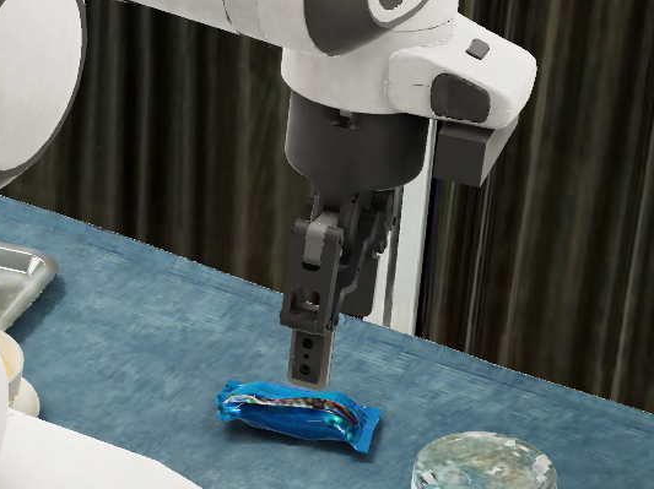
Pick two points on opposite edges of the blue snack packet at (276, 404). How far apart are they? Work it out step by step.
Physical span ≈ 11.7 cm
Opposite edges: (219, 392), (373, 427)
Apparent span = √((373 − 219)² + (427 − 392)²) = 158 px
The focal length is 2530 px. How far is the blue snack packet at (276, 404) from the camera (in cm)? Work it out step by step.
Depth = focal length × physical span / apparent span = 2530 × 11.7 / 158 = 187.3 cm
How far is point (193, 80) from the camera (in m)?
2.129
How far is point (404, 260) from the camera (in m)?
2.099
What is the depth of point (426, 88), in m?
1.292
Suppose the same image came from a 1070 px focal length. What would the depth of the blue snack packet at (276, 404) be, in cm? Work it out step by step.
Depth = focal length × physical span / apparent span = 1070 × 11.7 / 158 = 79.2 cm
